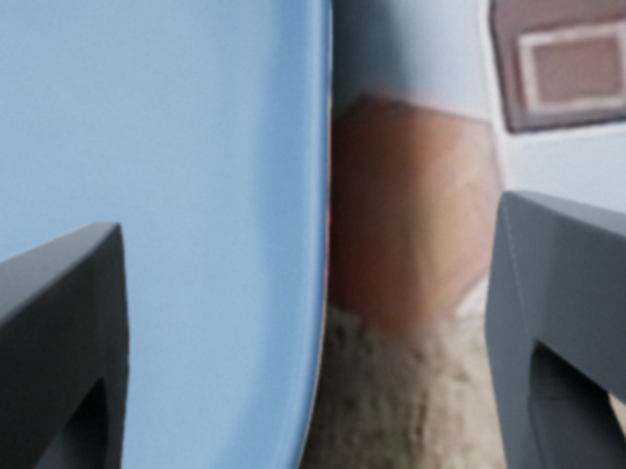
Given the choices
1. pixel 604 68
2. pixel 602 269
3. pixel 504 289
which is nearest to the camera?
pixel 602 269

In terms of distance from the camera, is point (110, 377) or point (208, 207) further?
point (208, 207)

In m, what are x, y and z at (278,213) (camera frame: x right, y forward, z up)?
(-0.005, 0.141, 0.003)

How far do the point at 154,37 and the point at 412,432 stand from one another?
6.6 cm

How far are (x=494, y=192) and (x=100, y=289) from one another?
7.4 centimetres

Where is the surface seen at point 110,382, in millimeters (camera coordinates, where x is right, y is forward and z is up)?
(-16, 84, -12)

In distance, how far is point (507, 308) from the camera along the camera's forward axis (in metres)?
0.089

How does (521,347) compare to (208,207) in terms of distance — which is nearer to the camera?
(521,347)

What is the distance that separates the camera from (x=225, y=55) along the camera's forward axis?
0.493 ft

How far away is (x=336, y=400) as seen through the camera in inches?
5.72

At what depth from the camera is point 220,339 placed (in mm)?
147

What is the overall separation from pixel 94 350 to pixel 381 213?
2.96 inches

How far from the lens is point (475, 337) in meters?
0.139

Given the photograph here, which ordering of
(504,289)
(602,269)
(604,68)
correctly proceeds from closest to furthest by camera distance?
(602,269) → (504,289) → (604,68)

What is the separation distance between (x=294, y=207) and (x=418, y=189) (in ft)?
0.057

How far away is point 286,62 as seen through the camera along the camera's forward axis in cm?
14.2

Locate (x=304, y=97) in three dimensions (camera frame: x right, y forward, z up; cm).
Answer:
(-0.1, 13.7, 1.7)

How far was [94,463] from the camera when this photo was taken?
0.262 feet

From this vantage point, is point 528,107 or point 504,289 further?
point 528,107

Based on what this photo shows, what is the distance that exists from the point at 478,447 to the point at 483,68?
48 millimetres

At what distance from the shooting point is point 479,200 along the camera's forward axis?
0.462ft

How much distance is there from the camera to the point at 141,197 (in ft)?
0.506

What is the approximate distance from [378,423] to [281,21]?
54 mm
